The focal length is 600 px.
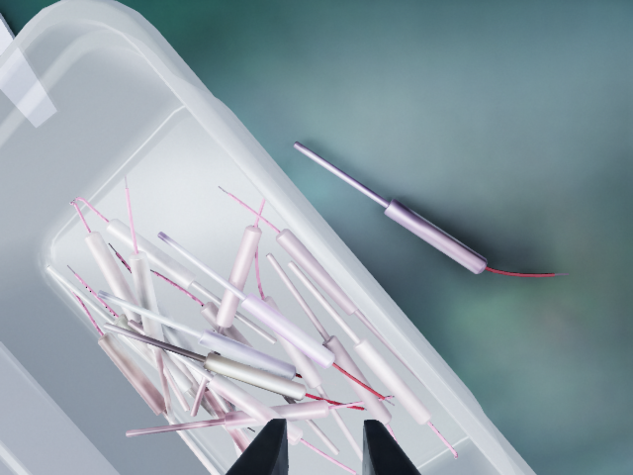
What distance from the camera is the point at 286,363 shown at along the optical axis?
211 millimetres

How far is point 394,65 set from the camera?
7.23 inches

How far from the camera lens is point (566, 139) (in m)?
0.179

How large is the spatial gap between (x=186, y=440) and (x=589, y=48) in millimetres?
189

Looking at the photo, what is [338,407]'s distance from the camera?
0.207m

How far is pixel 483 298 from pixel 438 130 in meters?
0.057

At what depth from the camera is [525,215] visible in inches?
7.37

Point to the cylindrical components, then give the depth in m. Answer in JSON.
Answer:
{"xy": [194, 374], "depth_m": 0.213}

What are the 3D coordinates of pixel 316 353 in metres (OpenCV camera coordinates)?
(0.000, 0.039, 0.199)

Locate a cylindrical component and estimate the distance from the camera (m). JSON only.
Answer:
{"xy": [438, 240], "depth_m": 0.189}

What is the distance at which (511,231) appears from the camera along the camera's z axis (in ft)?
0.621

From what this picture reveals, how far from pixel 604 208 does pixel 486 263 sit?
0.128 ft

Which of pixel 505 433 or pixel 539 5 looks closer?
pixel 539 5

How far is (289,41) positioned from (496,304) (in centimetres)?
10.8

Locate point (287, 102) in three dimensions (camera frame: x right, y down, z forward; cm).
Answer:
(-0.9, -4.4, 19.4)

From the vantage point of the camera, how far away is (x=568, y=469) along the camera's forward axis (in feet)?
0.678

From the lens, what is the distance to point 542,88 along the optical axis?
177mm

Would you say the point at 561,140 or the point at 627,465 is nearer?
the point at 561,140

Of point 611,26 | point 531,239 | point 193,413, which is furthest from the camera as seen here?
point 193,413
